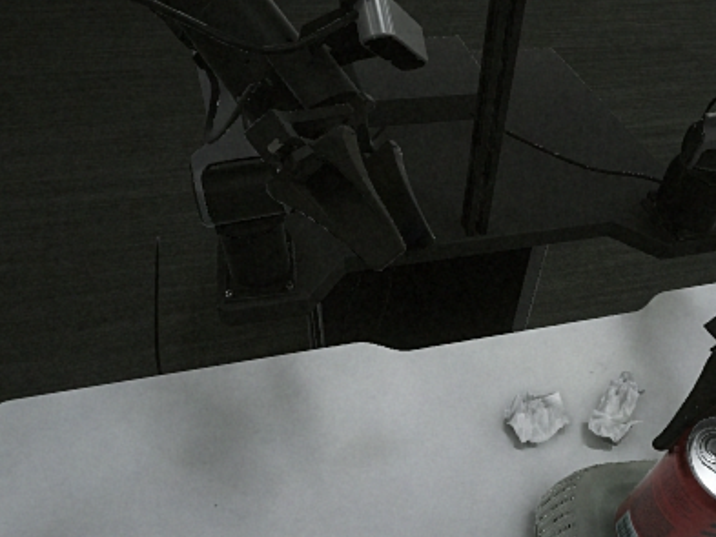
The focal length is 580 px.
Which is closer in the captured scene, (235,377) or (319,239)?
(235,377)

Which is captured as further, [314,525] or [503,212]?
[503,212]

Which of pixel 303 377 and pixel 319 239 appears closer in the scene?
pixel 303 377

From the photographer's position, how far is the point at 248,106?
1.145ft

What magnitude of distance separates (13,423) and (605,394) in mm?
614

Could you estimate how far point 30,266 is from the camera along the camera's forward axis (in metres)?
1.891

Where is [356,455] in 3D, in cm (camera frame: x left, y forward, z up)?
(-0.1, 59.6, -18.8)

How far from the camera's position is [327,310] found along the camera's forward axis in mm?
1182

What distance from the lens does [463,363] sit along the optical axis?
66.9 cm

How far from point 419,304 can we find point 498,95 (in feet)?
1.617

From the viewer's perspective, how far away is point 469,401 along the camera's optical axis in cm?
63.3

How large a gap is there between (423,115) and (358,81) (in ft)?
0.426

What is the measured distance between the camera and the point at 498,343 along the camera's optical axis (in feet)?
2.254

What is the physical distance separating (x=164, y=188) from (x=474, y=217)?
1634mm

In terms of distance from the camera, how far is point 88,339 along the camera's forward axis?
1.684 m

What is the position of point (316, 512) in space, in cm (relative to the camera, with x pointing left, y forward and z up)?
(3.6, 56.0, -22.7)

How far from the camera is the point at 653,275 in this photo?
1780mm
